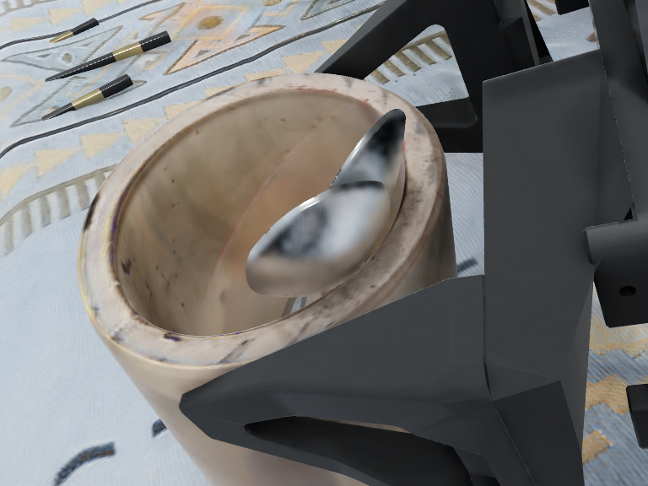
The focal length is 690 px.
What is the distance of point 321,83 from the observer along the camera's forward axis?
193 millimetres

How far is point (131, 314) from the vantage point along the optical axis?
154 mm

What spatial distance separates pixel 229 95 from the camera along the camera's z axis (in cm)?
20.0

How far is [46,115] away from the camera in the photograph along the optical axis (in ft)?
1.444

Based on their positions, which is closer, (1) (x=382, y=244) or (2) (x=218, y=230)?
(1) (x=382, y=244)

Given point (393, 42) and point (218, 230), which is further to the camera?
point (218, 230)

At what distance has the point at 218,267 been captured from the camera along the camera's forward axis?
0.226 m

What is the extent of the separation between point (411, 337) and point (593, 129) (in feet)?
0.154

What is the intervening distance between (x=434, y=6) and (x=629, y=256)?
10.8 cm

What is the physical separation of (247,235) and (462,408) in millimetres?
147

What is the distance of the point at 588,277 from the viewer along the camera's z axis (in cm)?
9.7

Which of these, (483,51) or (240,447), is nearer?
(240,447)

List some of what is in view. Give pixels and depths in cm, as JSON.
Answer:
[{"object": "silver spoon", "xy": [325, 248], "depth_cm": 13.2}, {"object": "black chopstick", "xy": [130, 51], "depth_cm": 47.9}]

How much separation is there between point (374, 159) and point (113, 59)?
1.293ft

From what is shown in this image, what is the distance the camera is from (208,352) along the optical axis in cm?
14.3

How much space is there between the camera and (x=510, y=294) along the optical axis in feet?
0.317

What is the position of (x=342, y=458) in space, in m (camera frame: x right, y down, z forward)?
(0.004, 0.044, 0.140)

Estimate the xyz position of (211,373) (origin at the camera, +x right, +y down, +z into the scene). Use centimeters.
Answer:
(-2.3, 2.7, 14.0)
